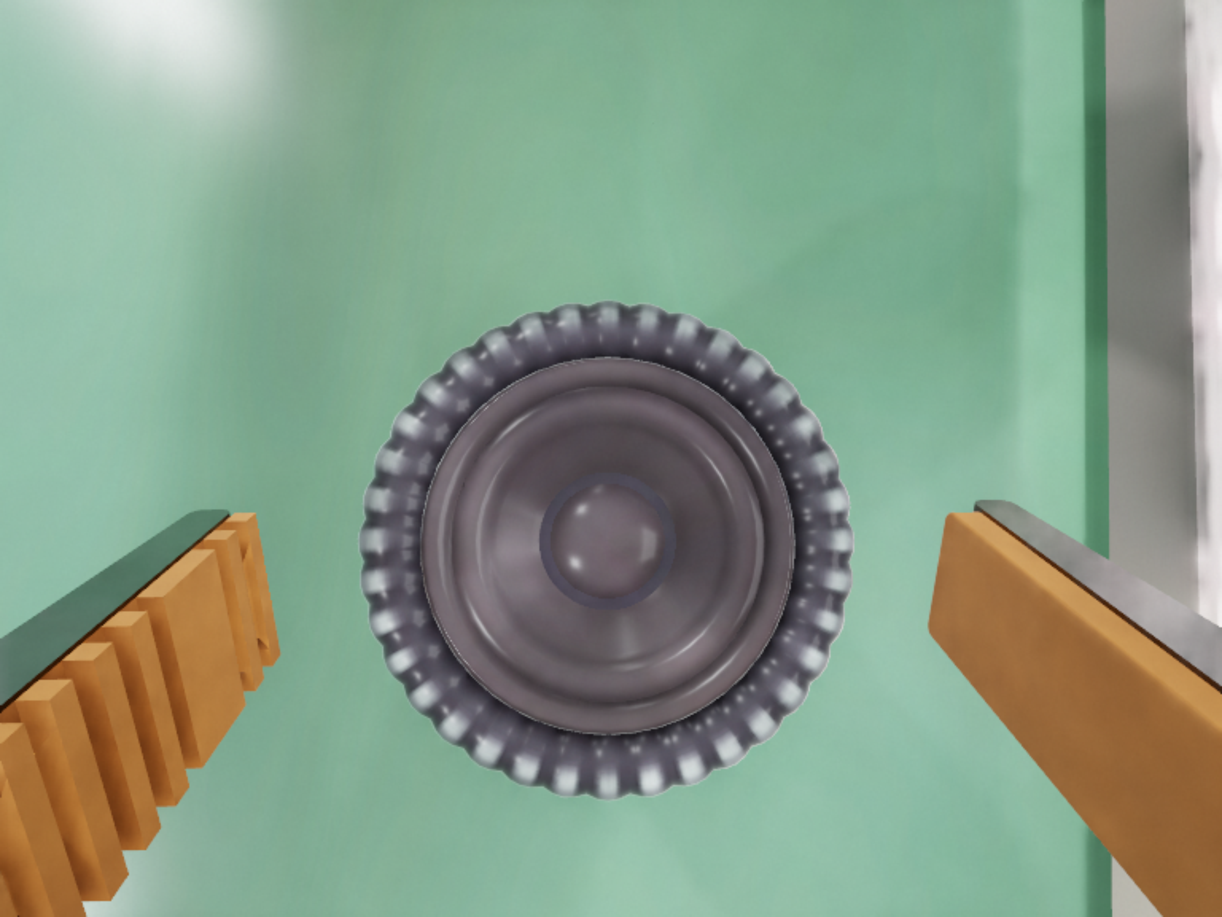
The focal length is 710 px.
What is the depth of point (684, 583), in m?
0.088
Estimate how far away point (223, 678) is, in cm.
6.2
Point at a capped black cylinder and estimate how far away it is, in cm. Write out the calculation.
Location: (605, 580)
Opposite edges: (606, 299), (606, 800)
Apparent span = 800 − 299 = 501 px
True span ≈ 5.8 cm
Depth = focal length × true span / apparent span = 710 × 5.8 / 501 = 8.2 cm
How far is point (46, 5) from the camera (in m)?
0.183
